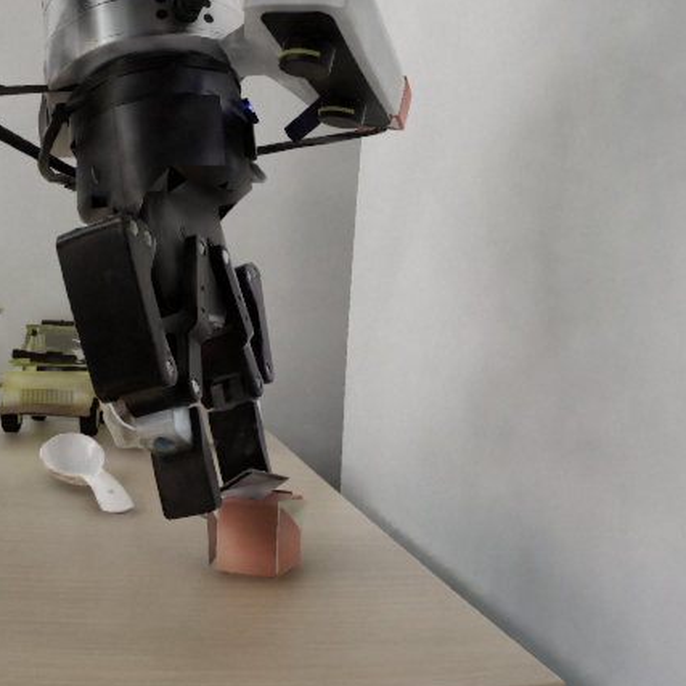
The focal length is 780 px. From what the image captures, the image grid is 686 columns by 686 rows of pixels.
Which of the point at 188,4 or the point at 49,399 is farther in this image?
the point at 49,399

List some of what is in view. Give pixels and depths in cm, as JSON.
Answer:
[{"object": "white spoon", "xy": [85, 457], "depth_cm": 50.4}]

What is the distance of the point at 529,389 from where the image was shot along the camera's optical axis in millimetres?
402

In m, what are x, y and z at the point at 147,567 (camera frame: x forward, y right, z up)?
(0.298, -0.081, -0.088)

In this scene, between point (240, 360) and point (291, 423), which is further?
point (291, 423)

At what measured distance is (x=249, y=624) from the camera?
0.791ft

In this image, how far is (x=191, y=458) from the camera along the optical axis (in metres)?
0.271

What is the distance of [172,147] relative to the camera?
0.281 metres

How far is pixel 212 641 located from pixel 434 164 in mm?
458

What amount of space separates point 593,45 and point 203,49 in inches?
7.33

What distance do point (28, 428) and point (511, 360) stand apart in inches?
21.73

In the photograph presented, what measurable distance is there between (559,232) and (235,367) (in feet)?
0.571

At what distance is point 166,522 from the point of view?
38.3 centimetres

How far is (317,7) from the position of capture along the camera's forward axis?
246mm

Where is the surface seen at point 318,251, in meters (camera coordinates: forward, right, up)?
(0.968, -0.031, 0.114)

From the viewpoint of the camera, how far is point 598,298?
0.335 metres

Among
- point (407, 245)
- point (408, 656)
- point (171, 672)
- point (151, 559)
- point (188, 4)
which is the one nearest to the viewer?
point (171, 672)

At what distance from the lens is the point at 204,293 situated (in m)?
0.289
